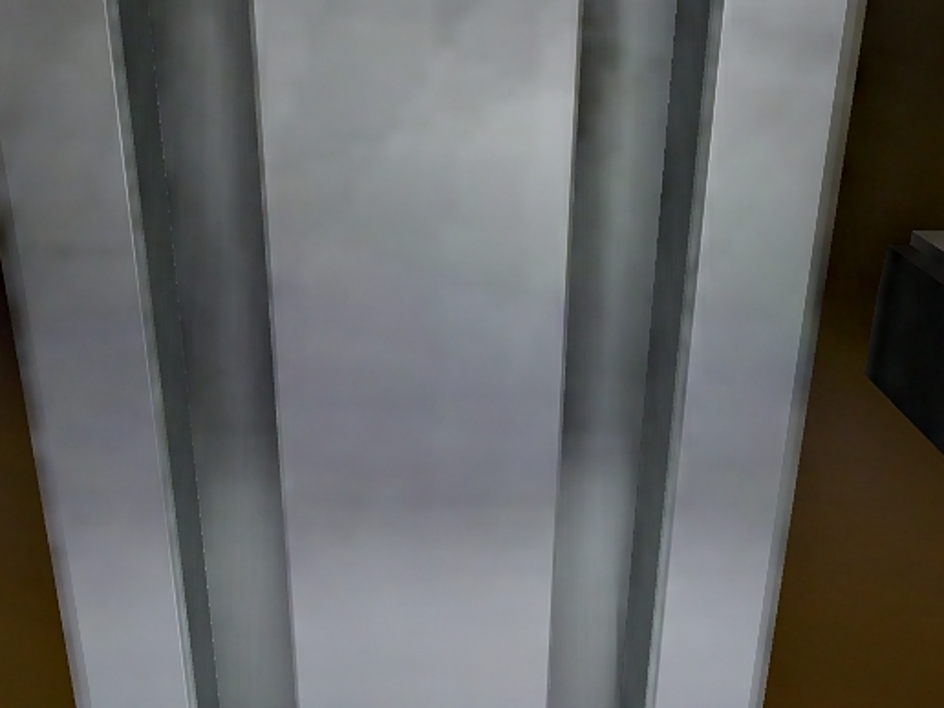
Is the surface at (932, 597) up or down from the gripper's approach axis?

down

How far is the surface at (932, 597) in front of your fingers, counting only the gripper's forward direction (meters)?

0.017 meters

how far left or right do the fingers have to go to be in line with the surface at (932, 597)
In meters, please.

right 0.064 meters

